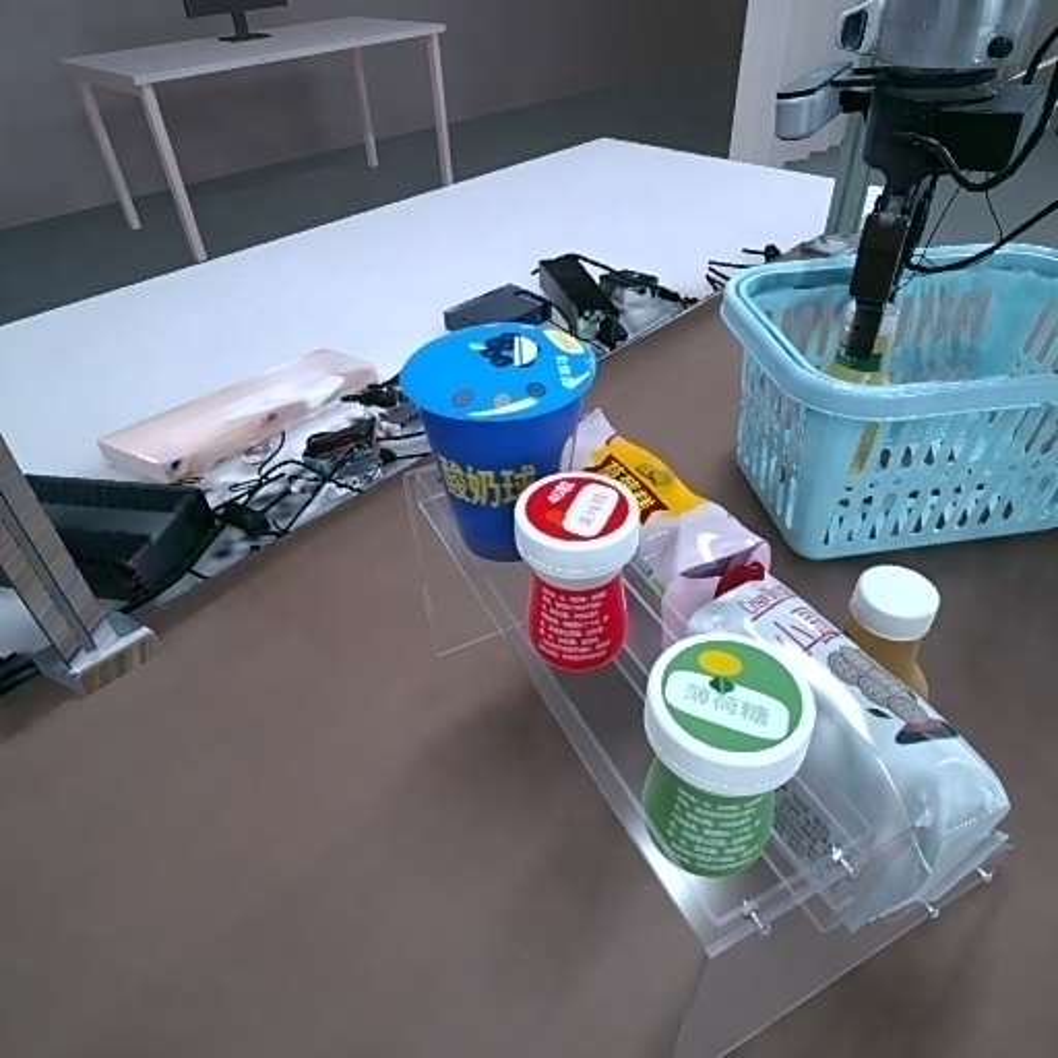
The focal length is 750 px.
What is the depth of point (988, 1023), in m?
0.378
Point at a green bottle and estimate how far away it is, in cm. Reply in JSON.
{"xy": [716, 699], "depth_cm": 24.7}
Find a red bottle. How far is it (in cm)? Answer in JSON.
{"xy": [594, 530], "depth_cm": 31.5}
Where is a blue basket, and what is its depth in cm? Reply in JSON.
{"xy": [943, 401], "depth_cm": 50.0}
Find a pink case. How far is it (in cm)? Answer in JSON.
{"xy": [263, 395], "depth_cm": 87.1}
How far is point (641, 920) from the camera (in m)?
0.423
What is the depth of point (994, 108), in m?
0.467
